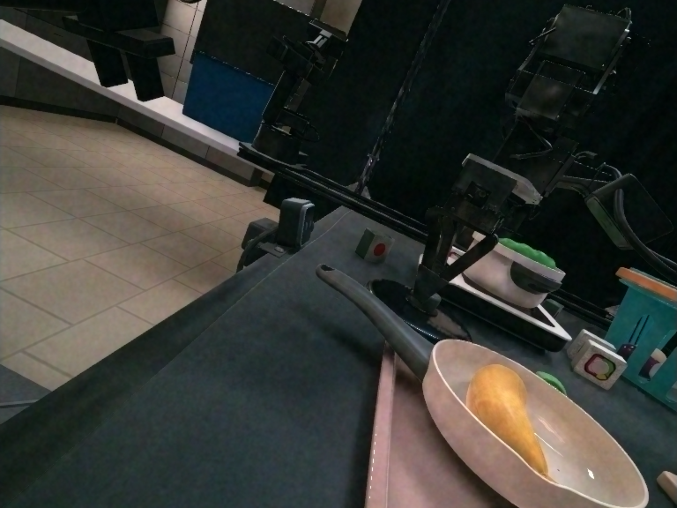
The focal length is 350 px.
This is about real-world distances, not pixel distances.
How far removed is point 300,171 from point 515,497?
75.1cm

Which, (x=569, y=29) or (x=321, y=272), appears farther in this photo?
(x=569, y=29)

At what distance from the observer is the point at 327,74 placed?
60.56 inches

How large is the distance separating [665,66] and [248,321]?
1068 mm

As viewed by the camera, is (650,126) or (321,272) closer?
(321,272)

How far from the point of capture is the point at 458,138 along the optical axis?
0.90 metres

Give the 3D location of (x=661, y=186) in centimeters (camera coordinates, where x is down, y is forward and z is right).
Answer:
(-16.0, 83.6, 76.5)

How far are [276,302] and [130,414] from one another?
0.13 m

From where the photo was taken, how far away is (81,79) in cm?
116.1

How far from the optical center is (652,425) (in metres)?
0.35

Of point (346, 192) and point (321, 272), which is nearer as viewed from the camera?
point (321, 272)

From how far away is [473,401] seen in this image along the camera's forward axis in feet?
0.63

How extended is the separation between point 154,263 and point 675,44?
1954mm

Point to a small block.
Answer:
[369,248]

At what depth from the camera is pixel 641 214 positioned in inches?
9.20

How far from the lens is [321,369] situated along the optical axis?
20.4 centimetres

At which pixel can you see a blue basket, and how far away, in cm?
[653, 291], 41.8 cm

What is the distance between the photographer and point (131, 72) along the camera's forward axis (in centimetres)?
28.6

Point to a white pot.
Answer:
(512,271)

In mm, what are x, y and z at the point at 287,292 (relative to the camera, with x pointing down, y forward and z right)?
(30, 276, -40)
